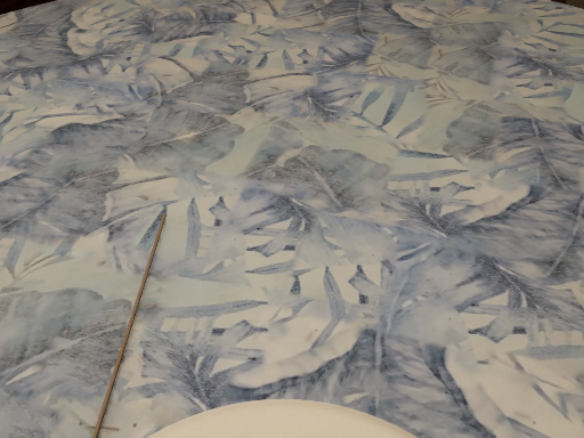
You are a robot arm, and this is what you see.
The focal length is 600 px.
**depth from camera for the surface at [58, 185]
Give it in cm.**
53.0 cm

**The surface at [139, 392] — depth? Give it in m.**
0.369 m

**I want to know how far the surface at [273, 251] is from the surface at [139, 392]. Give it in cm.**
14.5 cm

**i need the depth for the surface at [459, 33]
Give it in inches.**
28.7 in

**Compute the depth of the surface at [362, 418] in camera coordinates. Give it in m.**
0.073 m

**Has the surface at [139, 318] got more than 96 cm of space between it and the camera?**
Nope

